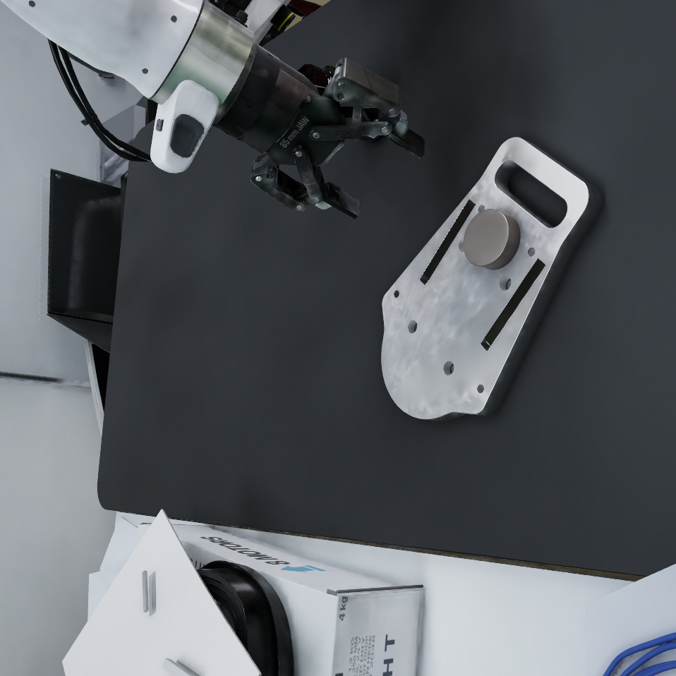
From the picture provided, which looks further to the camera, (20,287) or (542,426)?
(20,287)

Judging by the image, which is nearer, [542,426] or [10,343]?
[542,426]

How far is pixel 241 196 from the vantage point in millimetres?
1178

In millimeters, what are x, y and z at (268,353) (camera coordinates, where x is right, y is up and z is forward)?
(-91, -21, 1064)

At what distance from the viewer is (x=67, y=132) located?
240.7cm

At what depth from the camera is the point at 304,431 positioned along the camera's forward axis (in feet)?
3.21

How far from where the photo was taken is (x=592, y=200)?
2.262ft

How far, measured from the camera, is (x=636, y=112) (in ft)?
2.25

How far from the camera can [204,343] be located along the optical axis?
1.20 m

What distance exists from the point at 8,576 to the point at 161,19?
171.3 cm

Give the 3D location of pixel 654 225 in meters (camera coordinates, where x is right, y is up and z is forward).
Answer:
(0.258, 0.092, 0.657)

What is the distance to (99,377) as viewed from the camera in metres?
2.03

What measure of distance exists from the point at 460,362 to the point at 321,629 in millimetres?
285

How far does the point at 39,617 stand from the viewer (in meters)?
1.97

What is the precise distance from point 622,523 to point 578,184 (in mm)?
285

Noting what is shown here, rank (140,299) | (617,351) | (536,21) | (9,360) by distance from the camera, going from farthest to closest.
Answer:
(9,360) → (140,299) → (536,21) → (617,351)

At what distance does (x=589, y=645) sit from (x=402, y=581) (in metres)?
0.23

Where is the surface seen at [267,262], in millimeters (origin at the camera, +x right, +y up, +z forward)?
(-96, 103, 1099)

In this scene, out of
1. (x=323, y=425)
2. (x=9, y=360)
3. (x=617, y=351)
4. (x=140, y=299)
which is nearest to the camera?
(x=617, y=351)

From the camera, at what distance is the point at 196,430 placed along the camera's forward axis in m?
1.18

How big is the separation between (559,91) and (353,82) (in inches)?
9.05

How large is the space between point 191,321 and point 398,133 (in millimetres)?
644

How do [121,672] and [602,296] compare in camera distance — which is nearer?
[602,296]
